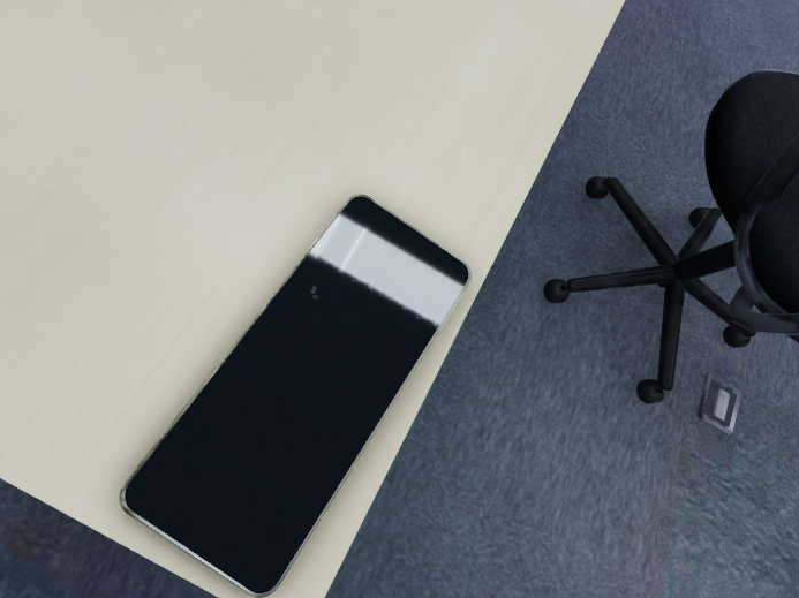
Would the black smartphone make it through a 3.2 centimeters-wide passage? True or false?
false
Work out how long the black smartphone is.
approximately 16 centimeters
what is distance of the black smartphone to the camera
approximately 20 centimeters
